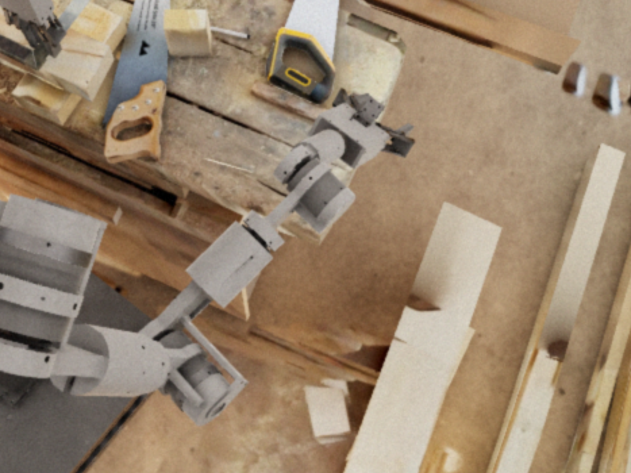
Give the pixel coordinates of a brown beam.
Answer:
(526,43)

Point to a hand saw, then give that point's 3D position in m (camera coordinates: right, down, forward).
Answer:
[135, 95], at (-0.345, -0.272, 1.705)

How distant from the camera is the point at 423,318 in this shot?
222.6 centimetres

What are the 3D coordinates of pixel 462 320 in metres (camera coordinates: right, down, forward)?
(0.373, 0.214, 2.226)

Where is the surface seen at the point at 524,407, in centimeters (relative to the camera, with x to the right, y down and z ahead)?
(55.7, 45.4, 233.4)

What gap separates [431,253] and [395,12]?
69.9 centimetres

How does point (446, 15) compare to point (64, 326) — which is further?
point (446, 15)

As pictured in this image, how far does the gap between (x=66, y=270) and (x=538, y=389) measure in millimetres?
1805

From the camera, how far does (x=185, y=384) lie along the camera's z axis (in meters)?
1.10

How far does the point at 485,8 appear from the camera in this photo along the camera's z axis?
5.931 ft

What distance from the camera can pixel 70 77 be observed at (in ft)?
5.29

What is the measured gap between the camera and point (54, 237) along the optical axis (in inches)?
30.65

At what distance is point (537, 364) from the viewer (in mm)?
2374

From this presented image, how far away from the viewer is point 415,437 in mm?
2126

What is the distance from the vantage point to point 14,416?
2.00 metres

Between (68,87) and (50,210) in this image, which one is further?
(68,87)

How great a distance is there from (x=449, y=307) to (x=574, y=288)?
440 millimetres

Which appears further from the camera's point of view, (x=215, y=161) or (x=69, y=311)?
(x=215, y=161)

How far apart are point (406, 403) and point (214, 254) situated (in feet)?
3.70
